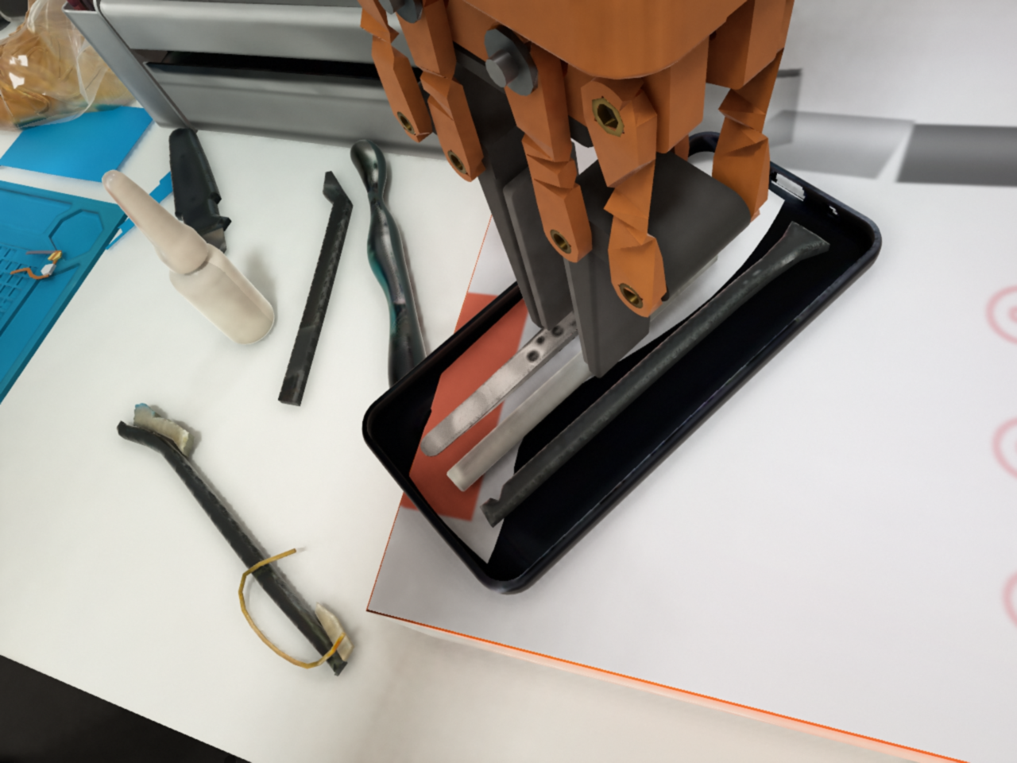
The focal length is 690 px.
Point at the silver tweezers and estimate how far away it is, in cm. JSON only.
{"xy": [502, 378], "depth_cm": 22.9}
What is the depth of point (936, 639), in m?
0.17
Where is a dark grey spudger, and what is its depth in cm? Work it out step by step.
Location: (728, 299)
Endpoints: (480, 508), (813, 232)
Size in the image = sqrt((813 - 480)^2 + (508 - 232)^2) = 433 px
True size: about 14.1 cm
Depth = focal length * true size / size in the image = 690 * 14.1 / 433 = 22.5 cm
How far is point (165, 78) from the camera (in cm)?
39.3
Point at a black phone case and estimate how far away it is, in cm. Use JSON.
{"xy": [697, 390], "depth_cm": 21.6}
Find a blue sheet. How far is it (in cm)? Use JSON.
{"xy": [103, 132], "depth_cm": 44.8}
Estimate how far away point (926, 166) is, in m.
0.24
